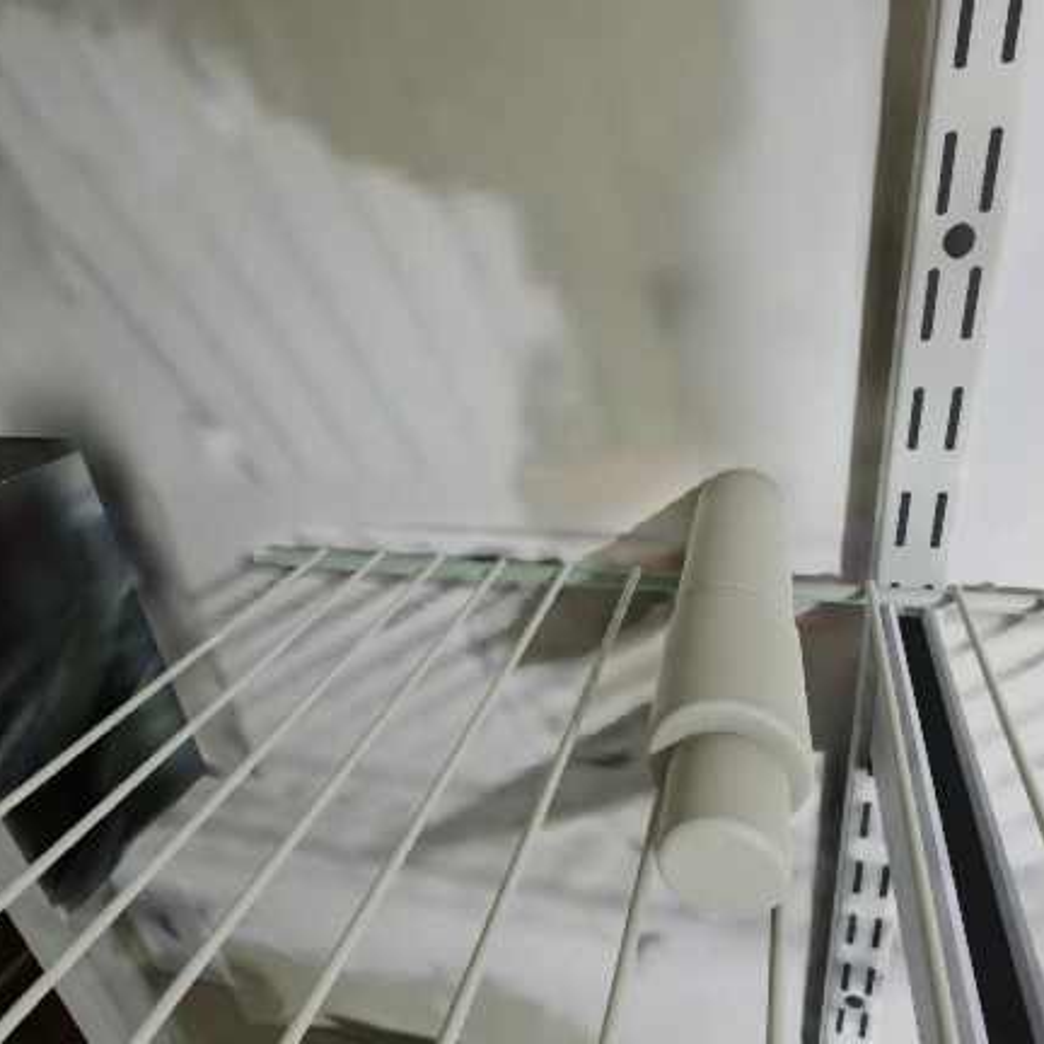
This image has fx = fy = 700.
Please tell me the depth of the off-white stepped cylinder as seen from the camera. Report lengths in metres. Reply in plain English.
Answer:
The depth at the off-white stepped cylinder is 0.14 m.
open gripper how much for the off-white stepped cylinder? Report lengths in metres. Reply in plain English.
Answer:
Measured across, the off-white stepped cylinder comes to 0.03 m.
